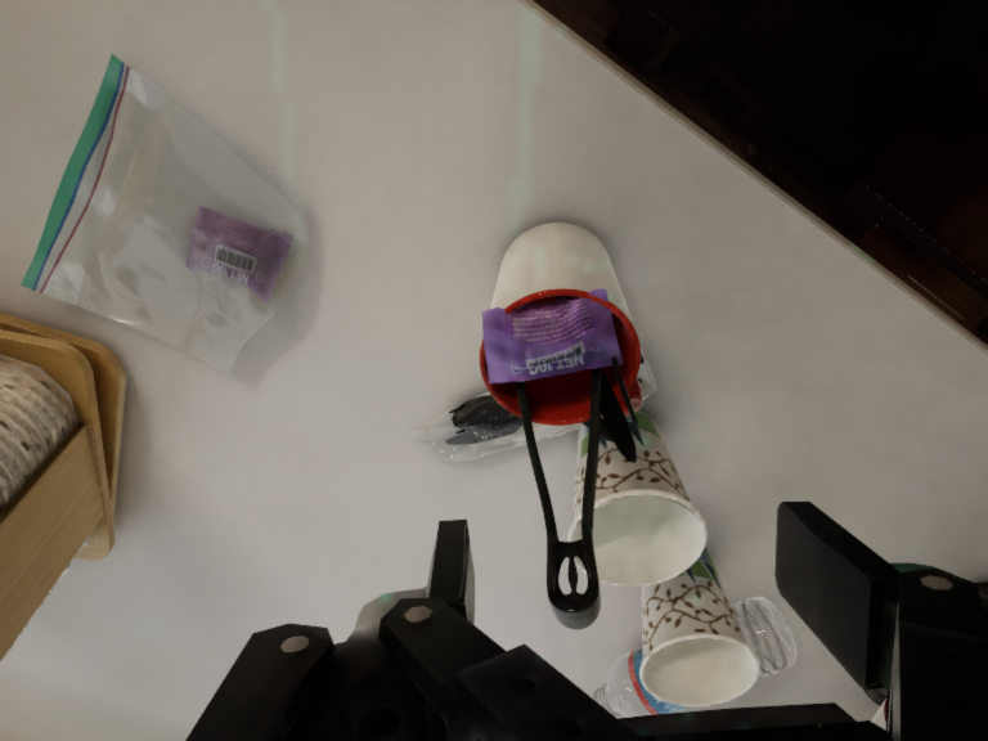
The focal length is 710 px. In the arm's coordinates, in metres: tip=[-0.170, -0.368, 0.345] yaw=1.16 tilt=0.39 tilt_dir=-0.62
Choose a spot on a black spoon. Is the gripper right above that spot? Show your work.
Black spoon: pixel (620, 426)
Where the gripper would land: (561, 148)
Offset right in the picture ≈ 0.029 m
Offset up in the picture ≈ -0.113 m
Picture right, in the arm's axes = (cos(yaw), sin(yaw)) = (cos(1.16), sin(1.16)) = (0.399, 0.917)
Picture up, in the arm's axes = (-sin(yaw), cos(yaw)) = (-0.917, 0.399)
Move = offset right * picture right + offset up * picture up = 0.029 * (0.399, 0.917) + (-0.113) * (-0.917, 0.399) = (0.115, -0.018) m
Goal = tip + move = (-0.170, -0.368) + (0.115, -0.018) = (-0.055, -0.386) m
Length of the move = sqrt(0.115^2 + (-0.018)^2) = 0.116 m
Lined up (within 0.02 m)? 0.116 >= 0.02, so no
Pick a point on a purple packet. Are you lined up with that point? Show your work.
Purple packet: pixel (558, 350)
Where the gripper would land: (561, 148)
Offset right in the picture ≈ -0.004 m
Offset up in the picture ≈ -0.068 m
Picture right, in the arm's axes = (cos(yaw), sin(yaw)) = (cos(1.16), sin(1.16)) = (0.399, 0.917)
Picture up, in the arm's axes = (-sin(yaw), cos(yaw)) = (-0.917, 0.399)
Move = offset right * picture right + offset up * picture up = -0.004 * (0.399, 0.917) + (-0.068) * (-0.917, 0.399) = (0.061, -0.031) m
Goal = tip + move = (-0.170, -0.368) + (0.061, -0.031) = (-0.109, -0.399) m
Length of the move = sqrt(0.061^2 + (-0.031)^2) = 0.068 m
Lined up (within 0.02 m)? 0.068 >= 0.02, so no
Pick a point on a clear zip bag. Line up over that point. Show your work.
Clear zip bag: pixel (170, 205)
Where the gripper would land: (561, 148)
Offset right in the picture ≈ -0.241 m
Offset up in the picture ≈ -0.023 m
Picture right, in the arm's axes = (cos(yaw), sin(yaw)) = (cos(1.16), sin(1.16)) = (0.399, 0.917)
Picture up, in the arm's axes = (-sin(yaw), cos(yaw)) = (-0.917, 0.399)
Move = offset right * picture right + offset up * picture up = -0.241 * (0.399, 0.917) + (-0.023) * (-0.917, 0.399) = (-0.075, -0.230) m
Goal = tip + move = (-0.170, -0.368) + (-0.075, -0.230) = (-0.245, -0.598) m
Length of the move = sqrt((-0.075)^2 + (-0.230)^2) = 0.242 m
Lined up before moving (within 0.02 m)? 0.242 >= 0.02, so no
